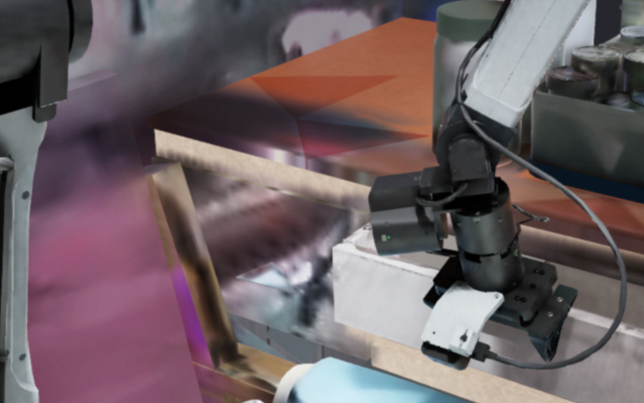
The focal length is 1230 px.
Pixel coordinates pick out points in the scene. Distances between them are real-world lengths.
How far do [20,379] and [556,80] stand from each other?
86.0cm

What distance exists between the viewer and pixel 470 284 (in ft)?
3.831

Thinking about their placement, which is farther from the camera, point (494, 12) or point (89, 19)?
point (494, 12)

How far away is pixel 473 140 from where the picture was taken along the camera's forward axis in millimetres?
1058

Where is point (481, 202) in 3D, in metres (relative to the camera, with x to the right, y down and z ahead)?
(0.143, 0.001, 1.103)

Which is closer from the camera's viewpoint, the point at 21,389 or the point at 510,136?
the point at 21,389

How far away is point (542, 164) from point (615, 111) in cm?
11.3

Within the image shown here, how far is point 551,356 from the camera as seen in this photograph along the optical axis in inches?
47.98

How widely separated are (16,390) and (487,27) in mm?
832

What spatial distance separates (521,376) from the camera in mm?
1271

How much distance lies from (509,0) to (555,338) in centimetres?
34.8

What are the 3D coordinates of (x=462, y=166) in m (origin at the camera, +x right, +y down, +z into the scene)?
(0.122, -0.030, 1.067)

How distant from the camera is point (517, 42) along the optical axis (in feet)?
3.419

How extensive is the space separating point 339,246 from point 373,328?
9.9 centimetres

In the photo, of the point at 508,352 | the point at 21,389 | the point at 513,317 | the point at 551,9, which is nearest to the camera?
the point at 21,389

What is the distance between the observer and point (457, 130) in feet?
3.507

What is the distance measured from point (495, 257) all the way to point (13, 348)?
606mm

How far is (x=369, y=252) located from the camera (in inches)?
53.31

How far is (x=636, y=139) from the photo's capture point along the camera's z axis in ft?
4.216

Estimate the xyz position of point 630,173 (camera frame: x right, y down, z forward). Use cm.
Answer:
(32.4, -2.9, 130.0)

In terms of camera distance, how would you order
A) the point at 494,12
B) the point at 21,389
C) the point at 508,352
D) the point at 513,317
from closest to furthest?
the point at 21,389
the point at 513,317
the point at 508,352
the point at 494,12

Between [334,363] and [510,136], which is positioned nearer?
[510,136]

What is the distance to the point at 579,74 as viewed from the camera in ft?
4.470
